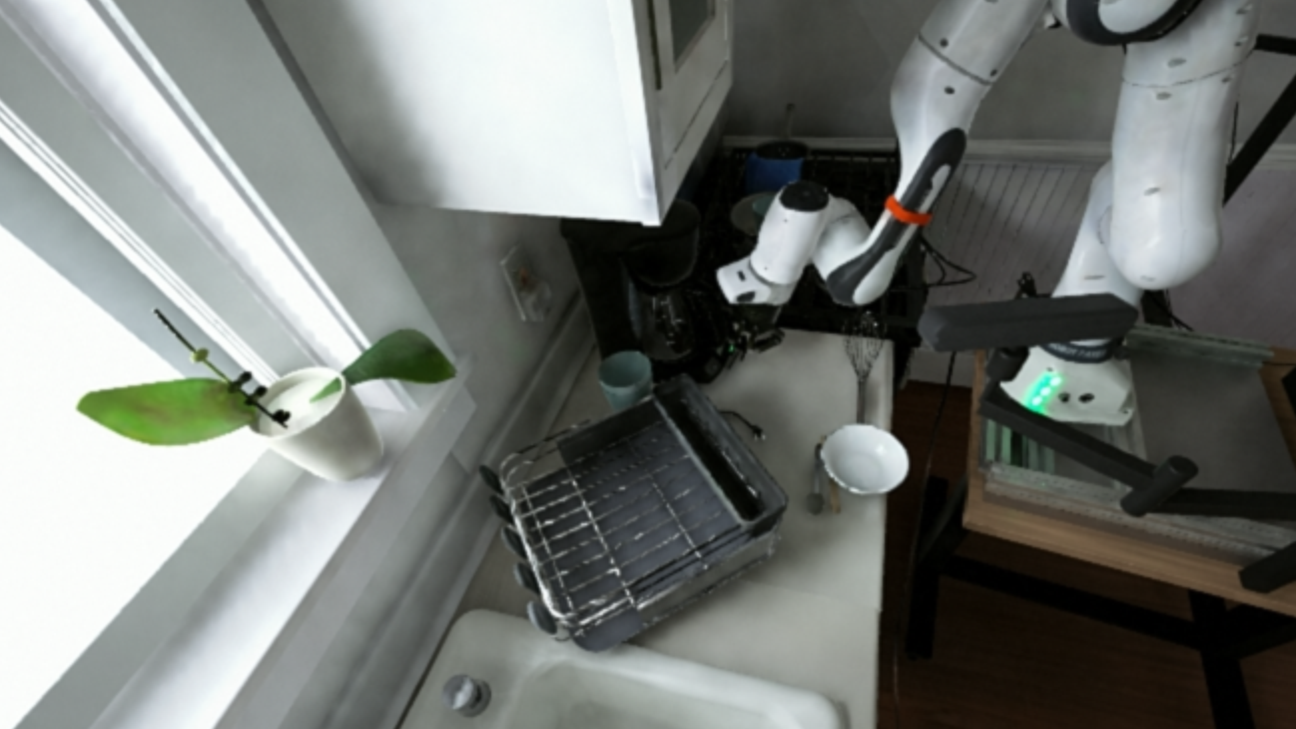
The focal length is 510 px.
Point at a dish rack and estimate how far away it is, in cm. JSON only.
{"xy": [667, 524], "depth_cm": 78.9}
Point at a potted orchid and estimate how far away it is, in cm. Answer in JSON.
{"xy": [342, 426], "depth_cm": 53.0}
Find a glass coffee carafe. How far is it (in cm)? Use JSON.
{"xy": [661, 328], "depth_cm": 94.0}
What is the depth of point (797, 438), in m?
0.91
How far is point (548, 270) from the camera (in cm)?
95.3
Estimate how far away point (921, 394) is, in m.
2.13
